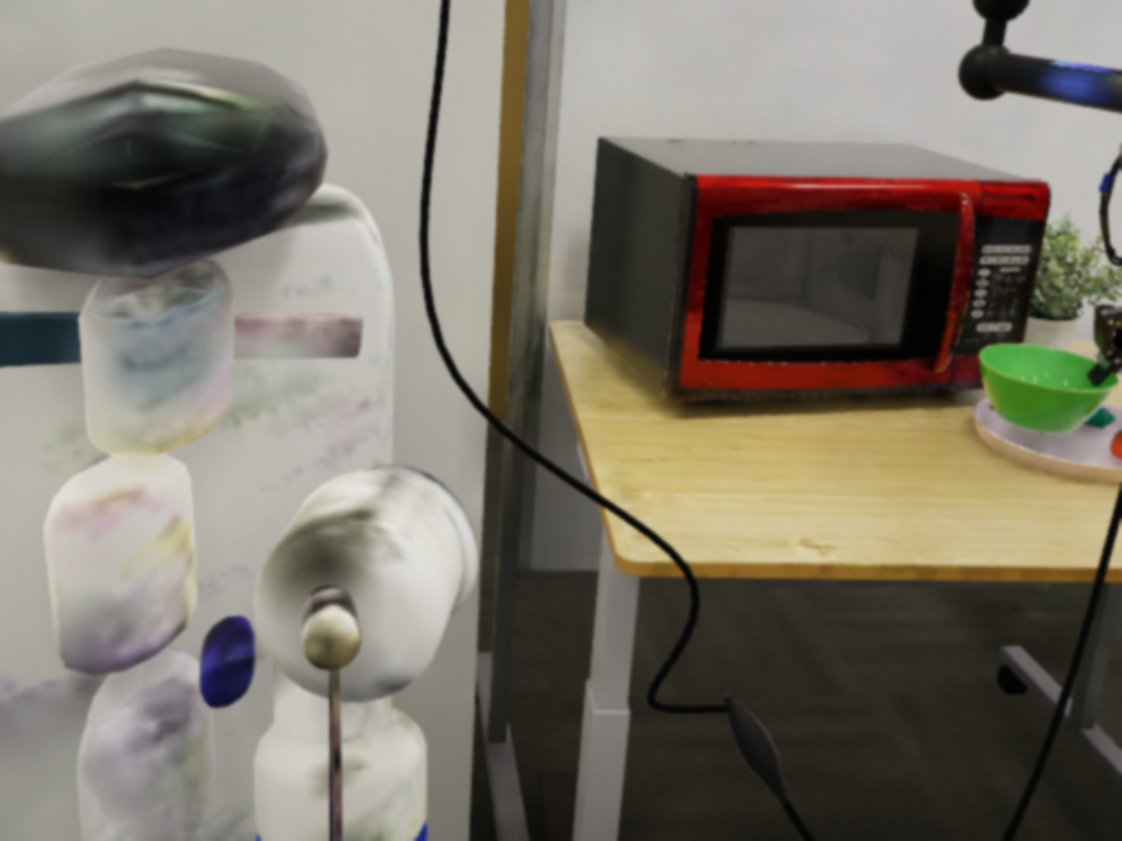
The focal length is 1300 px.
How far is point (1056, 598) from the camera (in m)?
2.983
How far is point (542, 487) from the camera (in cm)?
203.6
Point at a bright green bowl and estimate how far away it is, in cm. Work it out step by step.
Pixel: (1026, 388)
Edges: (982, 379), (1106, 400)
Size in pixels = √((1106 − 982)² + (400 − 379)²) = 126 px
Actual size ≈ 13.7 cm
Depth = focal length × actual size / size in pixels = 1300 × 13.7 / 126 = 141.3 cm
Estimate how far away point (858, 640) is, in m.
2.743
